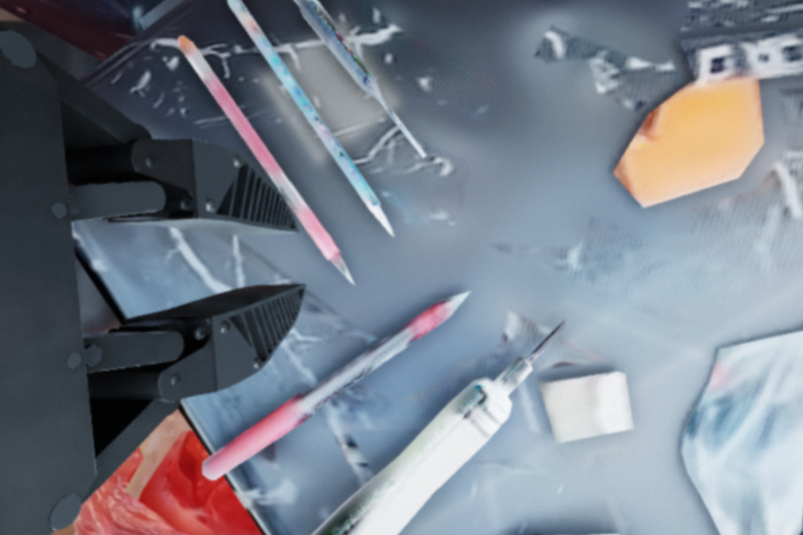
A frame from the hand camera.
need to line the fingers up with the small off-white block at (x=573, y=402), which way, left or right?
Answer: Right
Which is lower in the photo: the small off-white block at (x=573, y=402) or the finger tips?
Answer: The small off-white block at (x=573, y=402)
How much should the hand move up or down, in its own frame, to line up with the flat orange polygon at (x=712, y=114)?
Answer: Up by 72 mm
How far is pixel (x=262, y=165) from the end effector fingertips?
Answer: Approx. 70 mm
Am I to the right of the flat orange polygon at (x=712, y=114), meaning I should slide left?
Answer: No
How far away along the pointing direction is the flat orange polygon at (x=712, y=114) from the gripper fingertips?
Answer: Approx. 63 mm
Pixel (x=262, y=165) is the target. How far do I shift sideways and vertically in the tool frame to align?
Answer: Left by 28 mm, up by 48 mm
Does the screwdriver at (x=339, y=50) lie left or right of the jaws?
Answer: Right
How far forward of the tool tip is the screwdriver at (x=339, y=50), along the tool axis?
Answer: Approx. 43 mm
